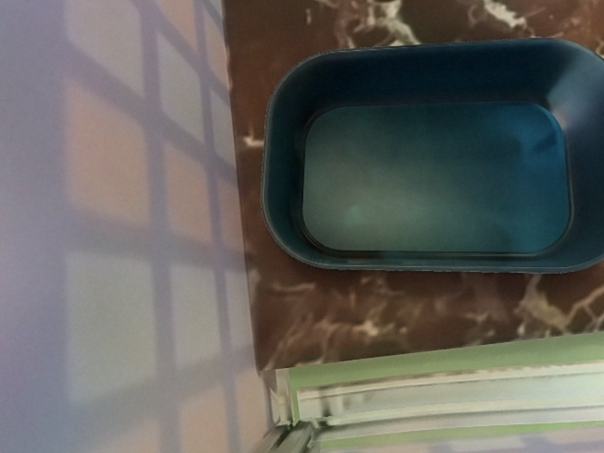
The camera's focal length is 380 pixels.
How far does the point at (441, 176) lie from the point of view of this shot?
11.7 in.
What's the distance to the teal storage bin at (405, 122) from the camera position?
12.3 in.
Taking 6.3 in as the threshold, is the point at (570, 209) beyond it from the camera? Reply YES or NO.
YES.
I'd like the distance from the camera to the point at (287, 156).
12.2 in.
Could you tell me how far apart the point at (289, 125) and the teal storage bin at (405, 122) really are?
3.8 in.
